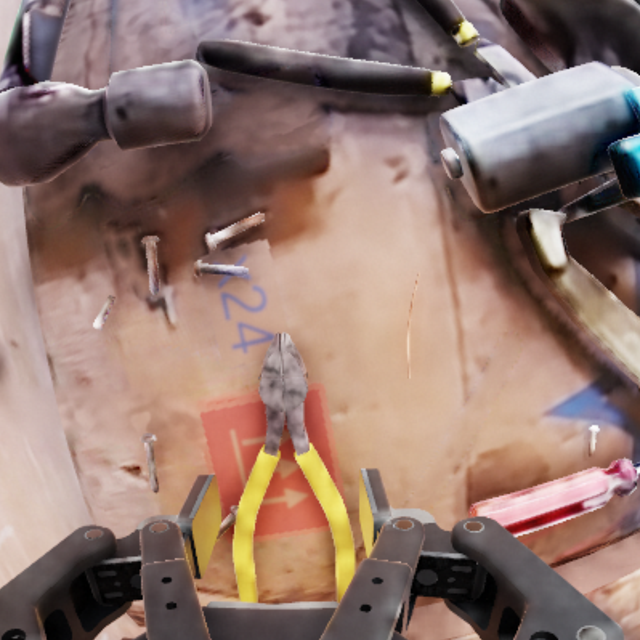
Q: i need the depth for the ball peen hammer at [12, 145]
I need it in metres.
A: About 0.112 m
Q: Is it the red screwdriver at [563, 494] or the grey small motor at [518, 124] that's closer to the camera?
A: The grey small motor
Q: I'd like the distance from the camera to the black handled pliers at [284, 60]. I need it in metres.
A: About 0.138 m
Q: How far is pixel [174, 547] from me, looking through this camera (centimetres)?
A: About 9.7 cm
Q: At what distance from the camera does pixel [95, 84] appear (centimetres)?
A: About 14.9 cm
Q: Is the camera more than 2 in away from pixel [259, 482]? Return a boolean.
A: True
